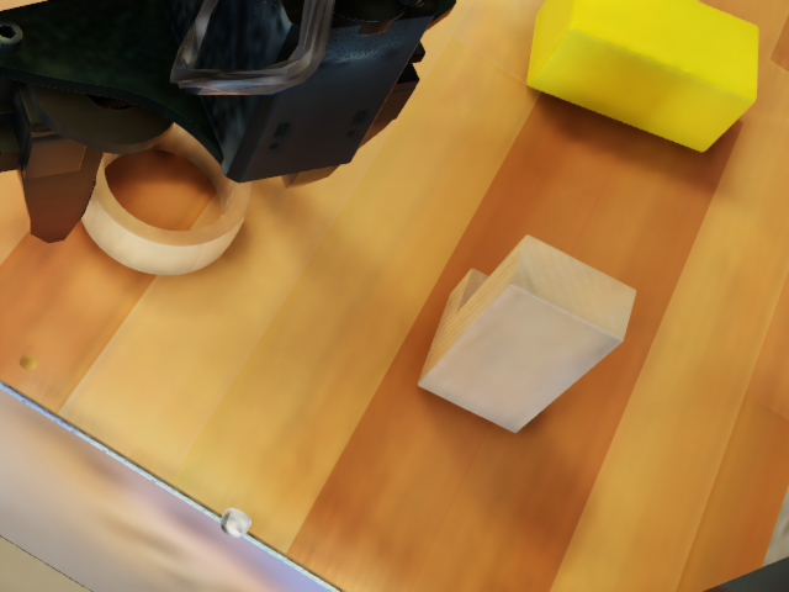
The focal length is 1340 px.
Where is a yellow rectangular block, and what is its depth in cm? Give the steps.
Location: (614, 65)
Opposite edges: (537, 14), (756, 98)
Span in pixels = √((756 - 537)² + (98 - 14)²) = 235 px
Real span ≈ 6.8 cm
Depth = focal length × real span / span in pixels = 1340 × 6.8 / 235 = 38.8 cm
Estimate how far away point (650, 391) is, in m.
0.36
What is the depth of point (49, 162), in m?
0.26
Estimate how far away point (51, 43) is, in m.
0.25
